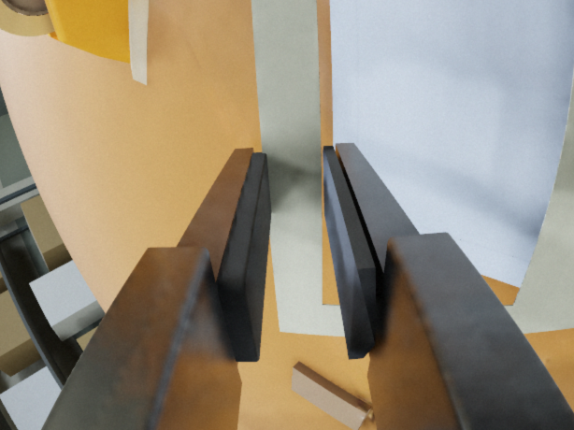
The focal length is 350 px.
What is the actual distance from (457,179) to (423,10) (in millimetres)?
65

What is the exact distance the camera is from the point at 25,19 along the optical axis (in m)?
0.17

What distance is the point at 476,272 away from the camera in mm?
27

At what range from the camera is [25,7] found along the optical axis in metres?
0.17

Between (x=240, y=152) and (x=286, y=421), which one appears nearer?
(x=240, y=152)

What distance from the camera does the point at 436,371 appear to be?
2.0 cm

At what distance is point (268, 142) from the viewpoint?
6.9 cm

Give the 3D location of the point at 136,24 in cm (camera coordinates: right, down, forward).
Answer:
(-11.4, -14.1, 21.5)

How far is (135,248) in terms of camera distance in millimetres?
429

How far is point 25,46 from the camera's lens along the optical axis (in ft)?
1.80

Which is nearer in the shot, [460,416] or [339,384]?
[460,416]

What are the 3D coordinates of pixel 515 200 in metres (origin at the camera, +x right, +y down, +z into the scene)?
(0.084, -0.004, 0.107)

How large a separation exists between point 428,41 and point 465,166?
4.8 centimetres

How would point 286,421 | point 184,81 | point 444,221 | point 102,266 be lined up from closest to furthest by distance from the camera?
1. point 444,221
2. point 184,81
3. point 286,421
4. point 102,266

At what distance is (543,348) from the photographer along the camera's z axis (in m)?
0.12

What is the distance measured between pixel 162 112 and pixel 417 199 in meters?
0.20

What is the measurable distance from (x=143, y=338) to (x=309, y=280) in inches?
2.55

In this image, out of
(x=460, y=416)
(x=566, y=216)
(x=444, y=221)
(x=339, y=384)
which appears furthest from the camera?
(x=339, y=384)

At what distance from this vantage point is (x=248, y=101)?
182 millimetres

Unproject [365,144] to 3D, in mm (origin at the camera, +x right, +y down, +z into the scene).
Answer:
(33, -30, 143)

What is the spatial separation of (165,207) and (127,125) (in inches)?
3.46

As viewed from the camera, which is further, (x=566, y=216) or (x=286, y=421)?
(x=286, y=421)
